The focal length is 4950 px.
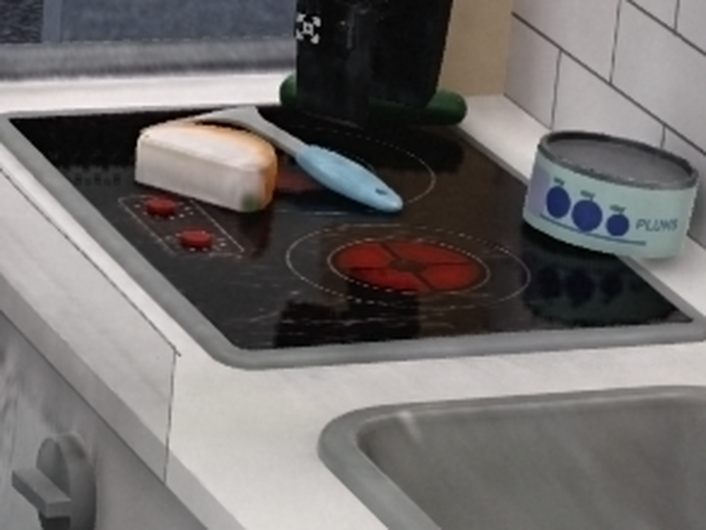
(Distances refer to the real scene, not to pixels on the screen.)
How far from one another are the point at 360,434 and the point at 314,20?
225mm

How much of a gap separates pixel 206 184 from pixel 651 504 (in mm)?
255

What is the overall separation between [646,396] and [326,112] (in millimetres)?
208

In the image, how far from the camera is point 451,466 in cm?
171.8

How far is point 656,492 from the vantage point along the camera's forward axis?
5.738 feet

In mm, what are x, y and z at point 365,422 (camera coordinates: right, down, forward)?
(4, 54, 1702)

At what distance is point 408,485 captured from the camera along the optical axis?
1712 mm

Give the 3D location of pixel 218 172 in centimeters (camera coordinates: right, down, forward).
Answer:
(-5.2, -3.6, 190.3)

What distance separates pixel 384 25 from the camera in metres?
1.93

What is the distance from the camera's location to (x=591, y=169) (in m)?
1.89

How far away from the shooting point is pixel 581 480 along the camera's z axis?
1.74 meters

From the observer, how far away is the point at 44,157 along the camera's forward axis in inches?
76.65

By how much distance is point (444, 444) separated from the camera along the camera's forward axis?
1.72 meters

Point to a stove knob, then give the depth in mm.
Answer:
(71, 521), 1778 mm

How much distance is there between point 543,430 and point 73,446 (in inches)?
6.88

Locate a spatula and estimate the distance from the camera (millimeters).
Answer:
[244,116], 1965 millimeters
